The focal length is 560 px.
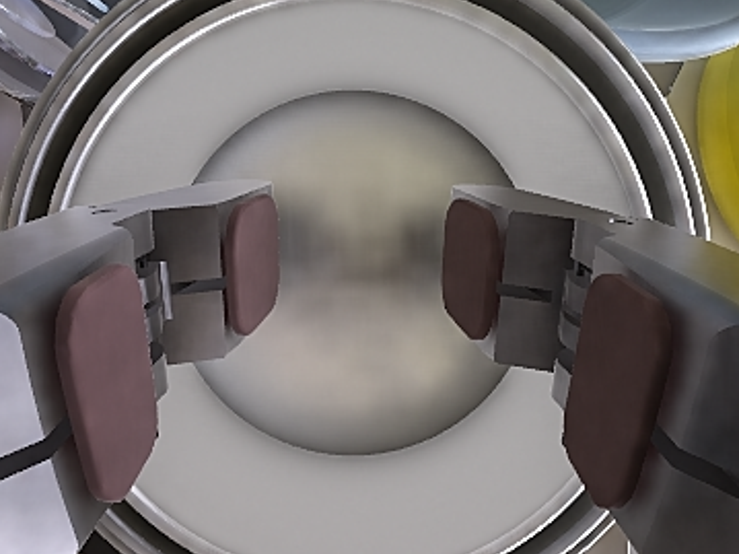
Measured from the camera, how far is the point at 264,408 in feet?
0.659

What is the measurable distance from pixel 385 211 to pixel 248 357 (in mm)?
73

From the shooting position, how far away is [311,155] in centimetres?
19.3

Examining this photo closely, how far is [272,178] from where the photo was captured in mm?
193

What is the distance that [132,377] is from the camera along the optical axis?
0.231ft

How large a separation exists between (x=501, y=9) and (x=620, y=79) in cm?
3.4

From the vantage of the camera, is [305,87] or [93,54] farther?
[305,87]

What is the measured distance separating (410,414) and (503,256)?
0.107m

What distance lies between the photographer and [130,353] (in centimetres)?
7.0

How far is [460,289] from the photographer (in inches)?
5.11

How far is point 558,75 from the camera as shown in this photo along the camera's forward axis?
117mm

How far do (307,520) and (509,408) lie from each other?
0.253 feet

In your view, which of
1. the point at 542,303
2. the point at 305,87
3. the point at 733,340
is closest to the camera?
the point at 733,340

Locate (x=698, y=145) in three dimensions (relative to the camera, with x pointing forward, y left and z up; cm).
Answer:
(29.1, -19.8, 8.5)

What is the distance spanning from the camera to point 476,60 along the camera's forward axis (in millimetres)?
137

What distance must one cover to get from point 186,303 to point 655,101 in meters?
0.121

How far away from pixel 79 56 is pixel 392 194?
11.3 centimetres

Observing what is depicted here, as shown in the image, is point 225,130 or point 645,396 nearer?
point 645,396

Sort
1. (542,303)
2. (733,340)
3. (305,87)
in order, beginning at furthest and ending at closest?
1. (305,87)
2. (542,303)
3. (733,340)

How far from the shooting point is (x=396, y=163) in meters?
0.193

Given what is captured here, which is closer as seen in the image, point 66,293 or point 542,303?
point 66,293

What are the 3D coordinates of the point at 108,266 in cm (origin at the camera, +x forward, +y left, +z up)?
(6.6, 3.4, 0.2)

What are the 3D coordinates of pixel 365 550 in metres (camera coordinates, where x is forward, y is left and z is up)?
(0.143, 0.001, -0.077)
